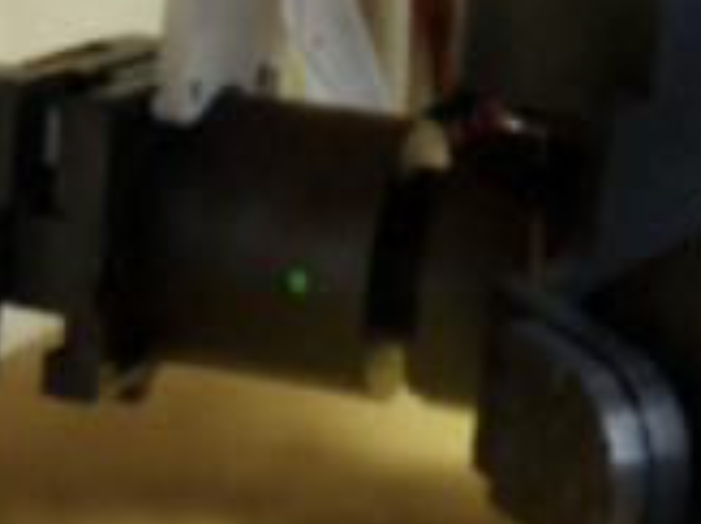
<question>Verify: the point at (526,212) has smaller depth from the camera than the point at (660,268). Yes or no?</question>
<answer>no</answer>
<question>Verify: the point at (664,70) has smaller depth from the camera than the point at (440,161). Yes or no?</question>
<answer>yes</answer>
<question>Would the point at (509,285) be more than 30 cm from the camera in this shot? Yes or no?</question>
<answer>yes</answer>
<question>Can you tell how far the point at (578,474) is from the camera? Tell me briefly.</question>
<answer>Somewhere near 37.4 cm.</answer>
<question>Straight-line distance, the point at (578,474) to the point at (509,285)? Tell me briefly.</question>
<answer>Looks like 4.4 cm.</answer>
